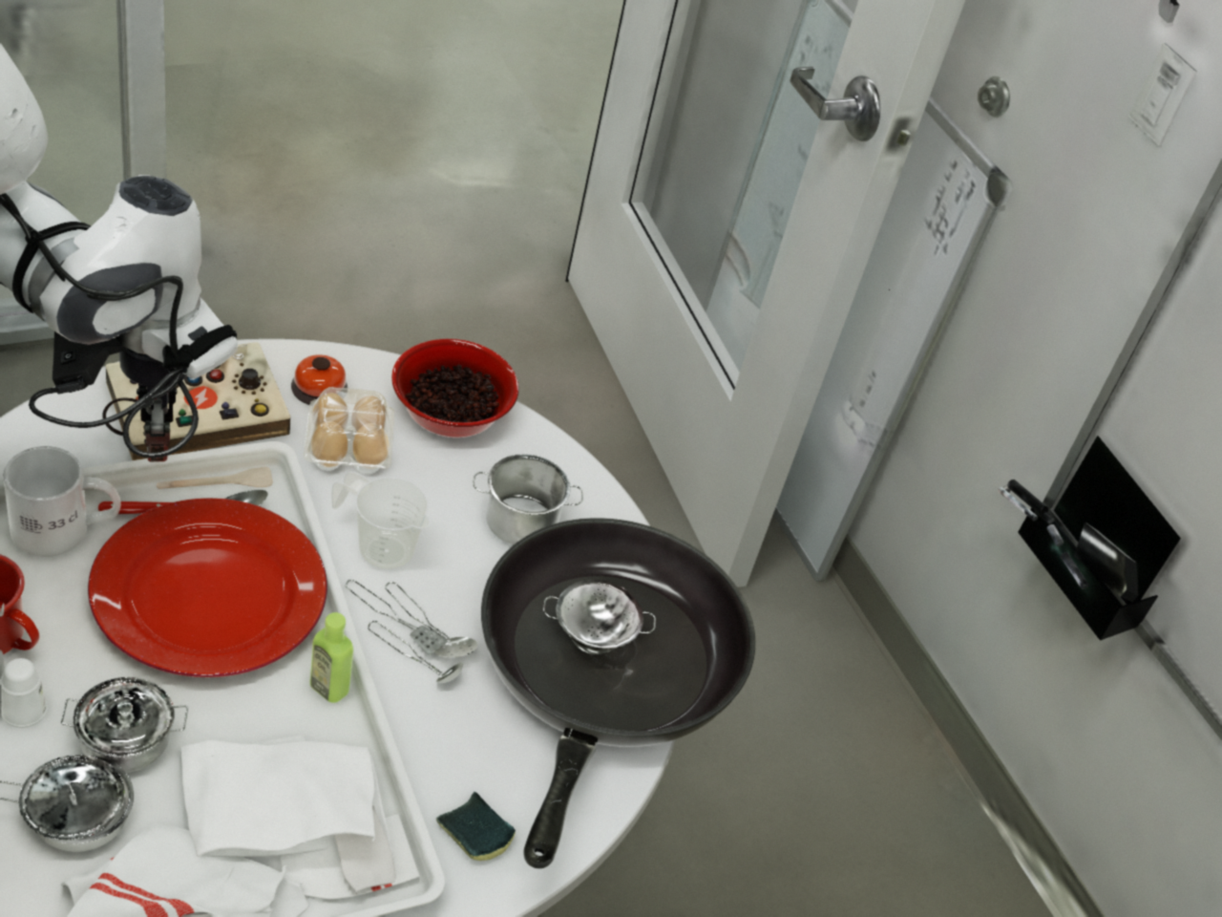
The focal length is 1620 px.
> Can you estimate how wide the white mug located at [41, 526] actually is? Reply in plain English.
About 0.4ft across.
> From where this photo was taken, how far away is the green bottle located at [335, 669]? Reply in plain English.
It's 5.6ft away.
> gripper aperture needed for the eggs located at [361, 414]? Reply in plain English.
Roughly 0.3ft.
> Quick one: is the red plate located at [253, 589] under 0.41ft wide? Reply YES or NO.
NO
